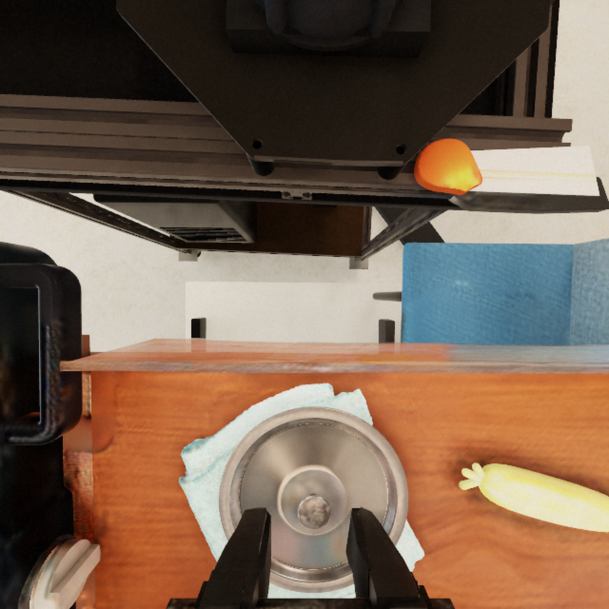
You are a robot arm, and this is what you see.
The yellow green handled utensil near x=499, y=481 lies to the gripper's right.
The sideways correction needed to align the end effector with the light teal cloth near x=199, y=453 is 0.060 m left.
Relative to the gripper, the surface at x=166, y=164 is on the left.
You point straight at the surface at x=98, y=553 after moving 0.117 m left and 0.029 m down.
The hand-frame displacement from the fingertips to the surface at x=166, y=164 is 0.079 m left, 0.186 m up and 0.022 m forward.
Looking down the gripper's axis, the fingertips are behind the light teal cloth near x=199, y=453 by 0.021 m.
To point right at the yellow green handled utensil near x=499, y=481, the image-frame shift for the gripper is up.
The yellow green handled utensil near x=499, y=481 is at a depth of 0.152 m.
